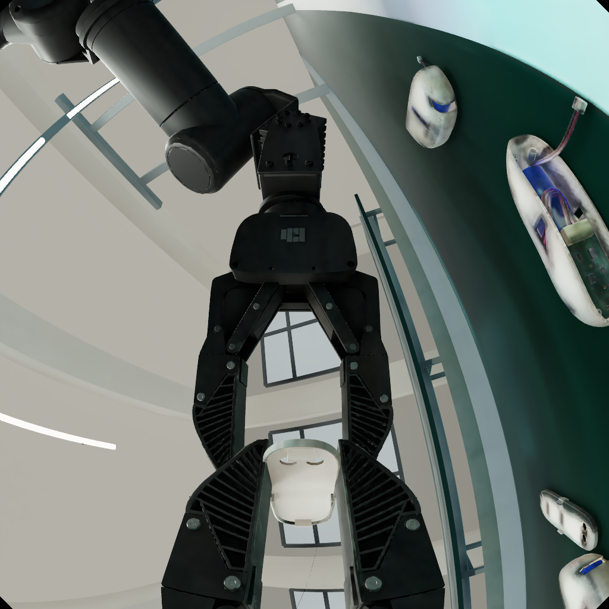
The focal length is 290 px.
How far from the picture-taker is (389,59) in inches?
9.34

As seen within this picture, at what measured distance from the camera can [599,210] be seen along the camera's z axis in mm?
75

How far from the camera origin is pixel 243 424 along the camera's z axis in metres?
0.159

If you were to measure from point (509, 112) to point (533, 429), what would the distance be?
25.2cm

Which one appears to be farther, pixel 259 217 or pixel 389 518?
pixel 259 217

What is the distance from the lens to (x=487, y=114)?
13.4 centimetres

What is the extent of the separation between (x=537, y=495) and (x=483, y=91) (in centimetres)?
34.1

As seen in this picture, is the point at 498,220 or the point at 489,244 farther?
the point at 489,244

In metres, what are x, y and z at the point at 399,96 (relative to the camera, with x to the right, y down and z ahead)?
(0.115, -0.253, 0.277)

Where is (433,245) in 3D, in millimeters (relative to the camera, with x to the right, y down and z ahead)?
(202, -91, 417)

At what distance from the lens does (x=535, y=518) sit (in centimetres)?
17.0

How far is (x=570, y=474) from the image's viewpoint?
0.121 metres

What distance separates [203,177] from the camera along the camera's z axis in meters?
0.242

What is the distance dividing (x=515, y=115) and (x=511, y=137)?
0.016 metres

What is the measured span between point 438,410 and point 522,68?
2036 millimetres

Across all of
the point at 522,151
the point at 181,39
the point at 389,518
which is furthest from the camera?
the point at 181,39

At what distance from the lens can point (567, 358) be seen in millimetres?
129
